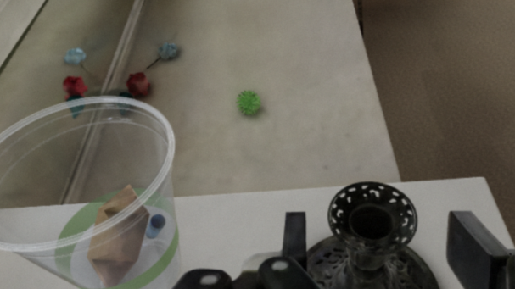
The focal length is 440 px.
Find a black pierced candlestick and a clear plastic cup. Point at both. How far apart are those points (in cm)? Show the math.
Black pierced candlestick: at (378, 283), depth ≈ 23.9 cm
Clear plastic cup: at (50, 176), depth ≈ 24.8 cm
Gap in the image plane ≈ 19.2 cm
Depth gap = 24.8 − 23.9 = 0.9 cm
Straight-line distance = √(gap in the image plane² + depth gap²) = √(19.2² + 0.9²) = 19.2 cm
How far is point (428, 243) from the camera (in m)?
0.300
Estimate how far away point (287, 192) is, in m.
0.333
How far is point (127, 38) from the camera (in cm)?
86.1
